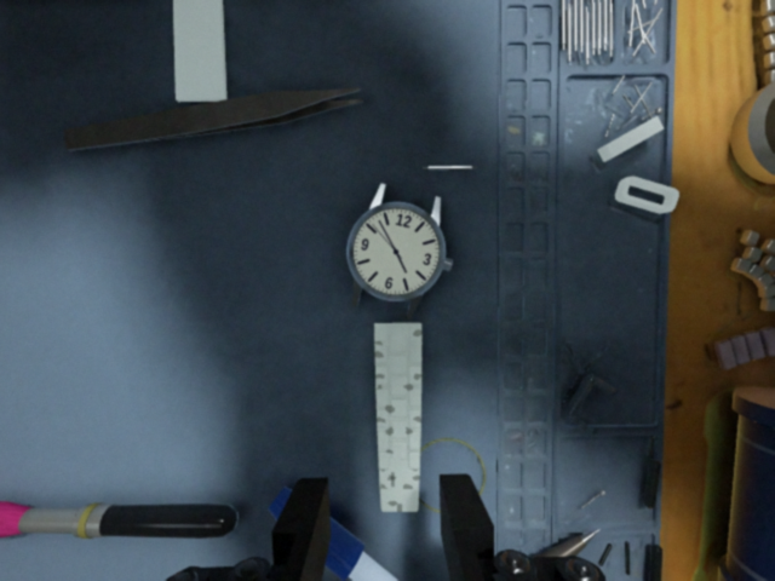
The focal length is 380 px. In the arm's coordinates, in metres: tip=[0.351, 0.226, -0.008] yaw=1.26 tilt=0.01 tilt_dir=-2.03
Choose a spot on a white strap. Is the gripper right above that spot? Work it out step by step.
White strap: at (204, 76)
Where the gripper would land: (387, 431)
Offset right in the picture ≈ -0.066 m
Offset up in the picture ≈ 0.126 m
Picture right, in the arm's axes = (cos(yaw), sin(yaw)) = (cos(1.26), sin(1.26)) = (0.306, 0.952)
Picture up, in the arm's axes = (-sin(yaw), cos(yaw)) = (-0.952, 0.306)
Move = offset right · picture right + offset up · picture up = -0.066 · (0.306, 0.952) + 0.126 · (-0.952, 0.306) = (-0.140, -0.024) m
New position = tip + move = (0.351, 0.226) + (-0.140, -0.024) = (0.211, 0.202) m
Length of the move = √((-0.140)² + (-0.024)²) = 0.142 m
Lined up (within 0.02 m)? 0.142 ≥ 0.02, so no
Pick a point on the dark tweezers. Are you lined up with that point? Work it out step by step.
Dark tweezers: at (228, 109)
Where the gripper would land: (387, 431)
Offset right in the picture ≈ -0.056 m
Offset up in the picture ≈ 0.113 m
Picture right, in the arm's axes = (cos(yaw), sin(yaw)) = (cos(1.26), sin(1.26)) = (0.306, 0.952)
Picture up, in the arm's axes = (-sin(yaw), cos(yaw)) = (-0.952, 0.306)
Move = offset right · picture right + offset up · picture up = -0.056 · (0.306, 0.952) + 0.113 · (-0.952, 0.306) = (-0.125, -0.019) m
New position = tip + move = (0.351, 0.226) + (-0.125, -0.019) = (0.226, 0.207) m
Length of the move = √((-0.125)² + (-0.019)²) = 0.126 m
Lined up (within 0.02 m)? 0.126 ≥ 0.02, so no
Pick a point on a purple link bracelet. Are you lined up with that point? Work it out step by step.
Purple link bracelet: at (744, 343)
Where the gripper would land: (387, 431)
Offset right in the picture ≈ 0.132 m
Offset up in the picture ≈ 0.031 m
Picture right, in the arm's axes = (cos(yaw), sin(yaw)) = (cos(1.26), sin(1.26)) = (0.306, 0.952)
Picture up, in the arm's axes = (-sin(yaw), cos(yaw)) = (-0.952, 0.306)
Move = offset right · picture right + offset up · picture up = 0.132 · (0.306, 0.952) + 0.031 · (-0.952, 0.306) = (0.011, 0.135) m
New position = tip + move = (0.351, 0.226) + (0.011, 0.135) = (0.362, 0.361) m
Length of the move = √(0.011² + 0.135²) = 0.135 m
Lined up (within 0.02 m)? 0.135 ≥ 0.02, so no
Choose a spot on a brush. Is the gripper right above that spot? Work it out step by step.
Brush: at (202, 524)
Where the gripper would land: (387, 431)
Offset right in the picture ≈ -0.067 m
Offset up in the picture ≈ -0.034 m
Picture right, in the arm's axes = (cos(yaw), sin(yaw)) = (cos(1.26), sin(1.26)) = (0.306, 0.952)
Picture up, in the arm's axes = (-sin(yaw), cos(yaw)) = (-0.952, 0.306)
Move = offset right · picture right + offset up · picture up = -0.067 · (0.306, 0.952) + (-0.034) · (-0.952, 0.306) = (0.012, -0.074) m
New position = tip + move = (0.351, 0.226) + (0.012, -0.074) = (0.363, 0.152) m
Length of the move = √(0.012² + (-0.074)²) = 0.075 m
Lined up (within 0.02 m)? 0.075 ≥ 0.02, so no
